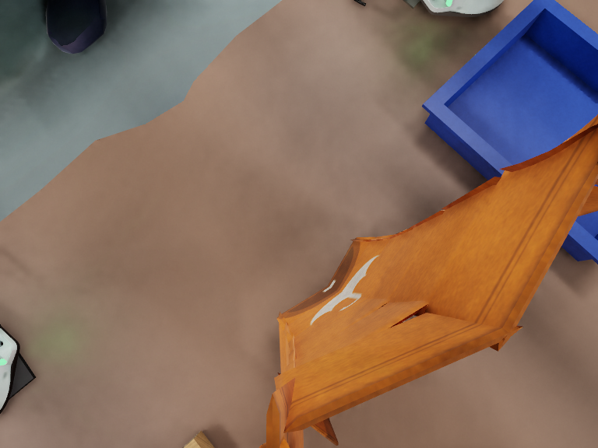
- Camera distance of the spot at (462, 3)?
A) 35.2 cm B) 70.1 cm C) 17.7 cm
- B)
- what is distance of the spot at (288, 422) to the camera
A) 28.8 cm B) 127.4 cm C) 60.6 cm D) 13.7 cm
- D)
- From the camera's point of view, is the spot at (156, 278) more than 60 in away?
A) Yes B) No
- B)
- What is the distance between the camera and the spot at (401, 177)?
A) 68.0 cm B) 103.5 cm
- A)
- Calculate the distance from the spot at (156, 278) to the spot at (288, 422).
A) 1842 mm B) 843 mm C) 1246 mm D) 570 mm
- D)
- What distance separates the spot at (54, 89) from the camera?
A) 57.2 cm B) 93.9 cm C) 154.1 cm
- C)
